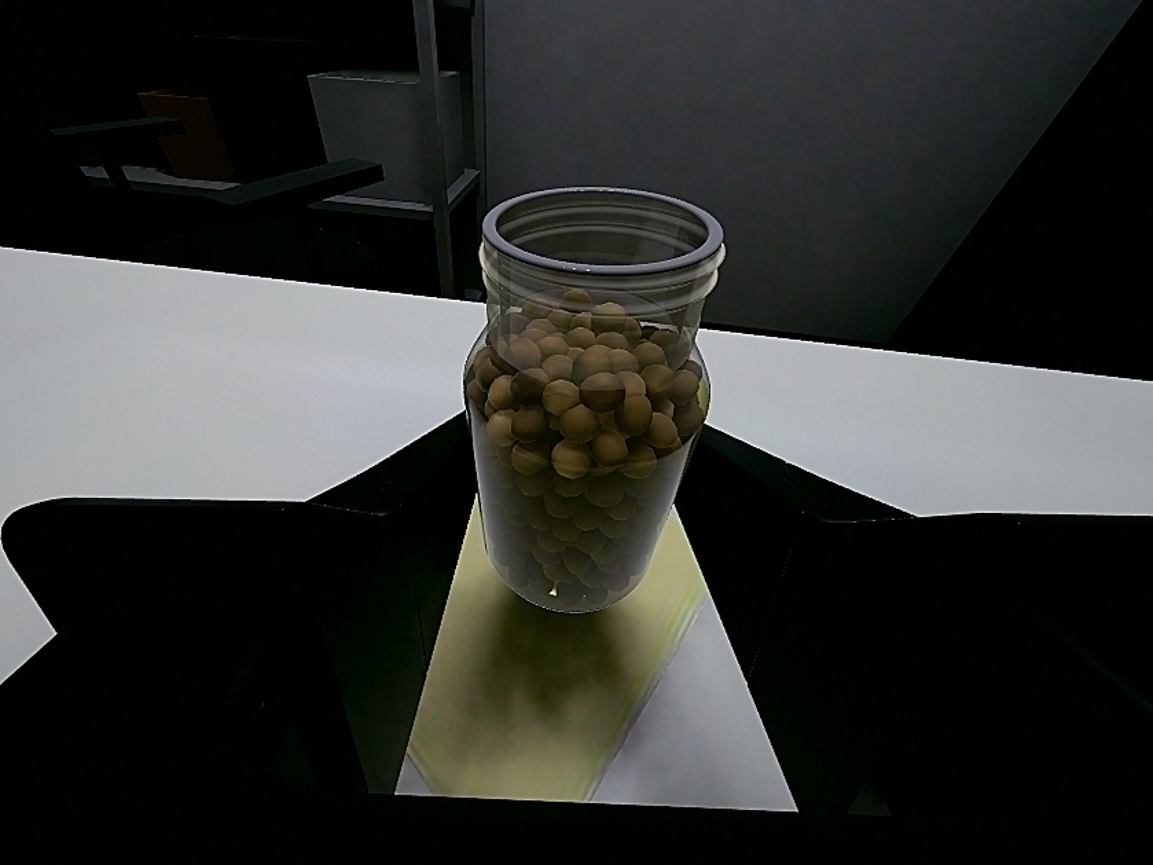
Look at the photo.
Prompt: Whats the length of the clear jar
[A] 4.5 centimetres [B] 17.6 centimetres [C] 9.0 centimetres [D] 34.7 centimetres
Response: C

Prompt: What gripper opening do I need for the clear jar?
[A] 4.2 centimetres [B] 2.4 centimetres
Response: A

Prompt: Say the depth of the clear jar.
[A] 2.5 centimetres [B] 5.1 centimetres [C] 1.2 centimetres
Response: B

